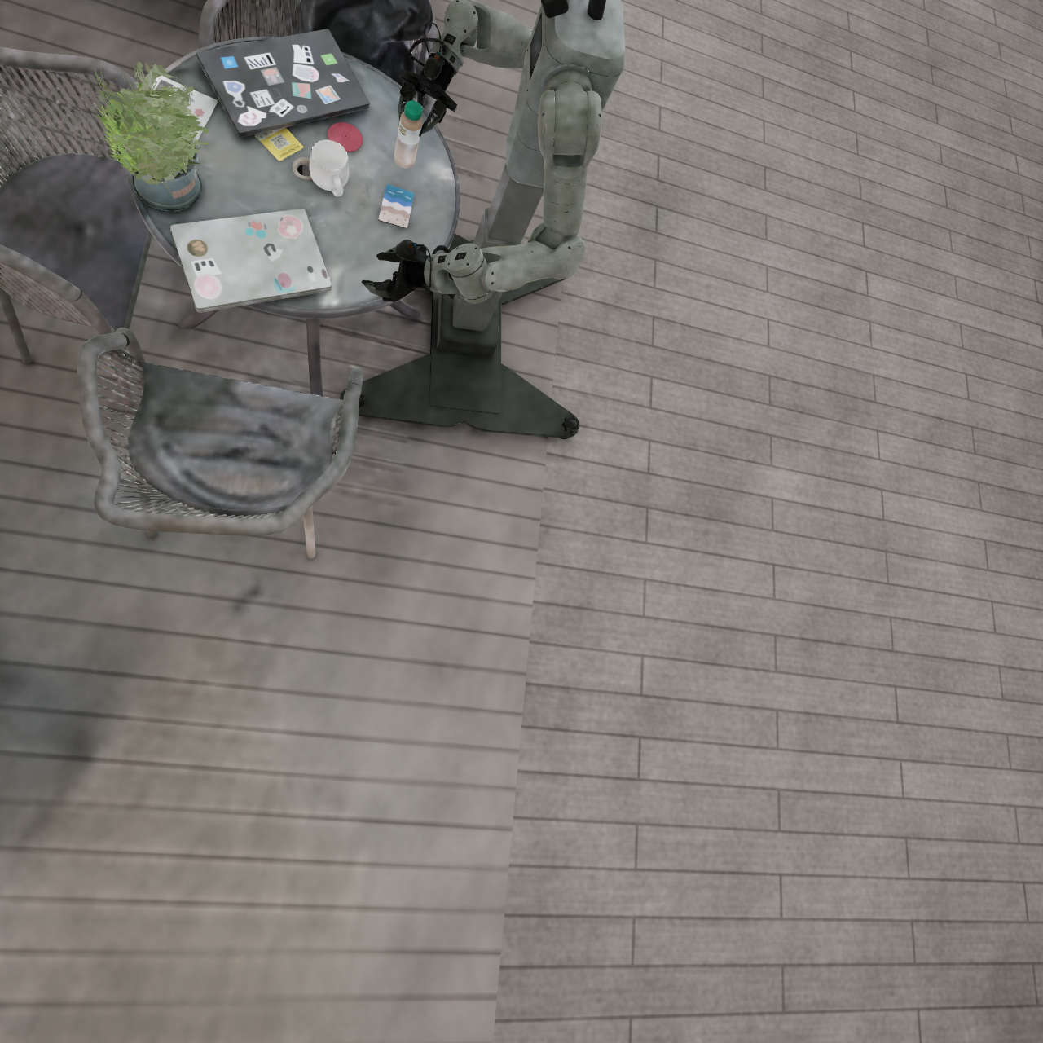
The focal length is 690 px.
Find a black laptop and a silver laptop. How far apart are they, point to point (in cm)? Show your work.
Black laptop: pixel (246, 88), depth: about 174.0 cm
Silver laptop: pixel (221, 280), depth: about 160.1 cm
Offset across the image: about 53.2 cm
Depth offset = 174.0 - 160.1 = 13.9 cm
Total distance = sqrt(offset across the image^2 + depth offset^2) = sqrt(53.2^2 + 13.9^2) = 55.0 cm
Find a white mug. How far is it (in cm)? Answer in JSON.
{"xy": [325, 162], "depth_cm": 176.6}
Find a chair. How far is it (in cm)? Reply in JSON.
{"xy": [68, 235], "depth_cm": 184.6}
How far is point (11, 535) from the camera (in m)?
1.997
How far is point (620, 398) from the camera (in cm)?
273.7
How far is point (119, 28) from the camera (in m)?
2.500
